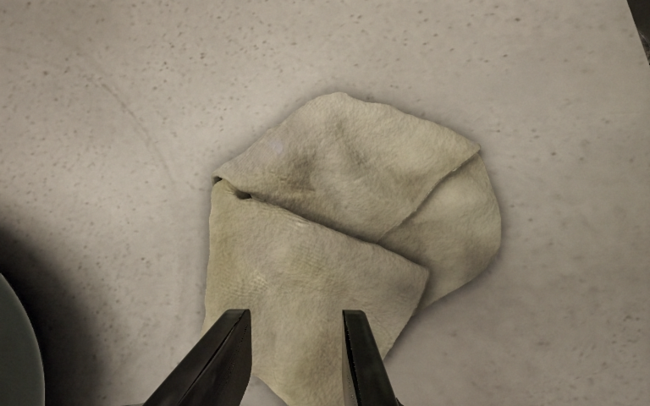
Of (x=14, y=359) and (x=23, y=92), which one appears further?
(x=23, y=92)

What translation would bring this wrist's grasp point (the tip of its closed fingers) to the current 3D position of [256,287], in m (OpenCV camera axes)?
(-0.032, 0.009, 0.059)

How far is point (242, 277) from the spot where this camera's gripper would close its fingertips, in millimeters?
68

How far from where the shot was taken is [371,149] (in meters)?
0.120

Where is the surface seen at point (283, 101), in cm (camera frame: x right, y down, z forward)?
(-2.6, -6.3, 12.7)

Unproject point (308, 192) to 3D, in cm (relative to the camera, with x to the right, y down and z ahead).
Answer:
(-1.0, -0.6, 12.2)

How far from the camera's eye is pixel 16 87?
0.130 metres

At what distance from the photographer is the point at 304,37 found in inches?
4.96

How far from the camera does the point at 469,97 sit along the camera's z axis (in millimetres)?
125

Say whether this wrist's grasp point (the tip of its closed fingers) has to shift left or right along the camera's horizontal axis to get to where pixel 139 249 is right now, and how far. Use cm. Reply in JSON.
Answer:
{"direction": "left", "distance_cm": 11.1}

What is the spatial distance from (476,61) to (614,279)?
0.160 metres

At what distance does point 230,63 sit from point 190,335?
175 millimetres

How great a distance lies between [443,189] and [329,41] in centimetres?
11.4

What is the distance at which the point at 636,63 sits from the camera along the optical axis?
123 mm

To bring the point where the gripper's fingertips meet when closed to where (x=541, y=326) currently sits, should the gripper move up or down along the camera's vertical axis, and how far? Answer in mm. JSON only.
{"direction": "down", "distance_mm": 37}

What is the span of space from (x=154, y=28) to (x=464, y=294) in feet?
0.841

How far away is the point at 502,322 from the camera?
0.128m

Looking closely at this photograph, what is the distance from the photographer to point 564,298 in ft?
0.417

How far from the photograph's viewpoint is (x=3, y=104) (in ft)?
0.429

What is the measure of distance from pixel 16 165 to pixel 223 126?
0.138 meters

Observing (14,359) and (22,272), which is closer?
(14,359)

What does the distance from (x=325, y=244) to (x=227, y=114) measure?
3.98 inches

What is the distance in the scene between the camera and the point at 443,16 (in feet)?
0.407

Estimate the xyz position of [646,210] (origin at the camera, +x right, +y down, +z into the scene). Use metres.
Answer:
(0.197, 0.004, 0.125)
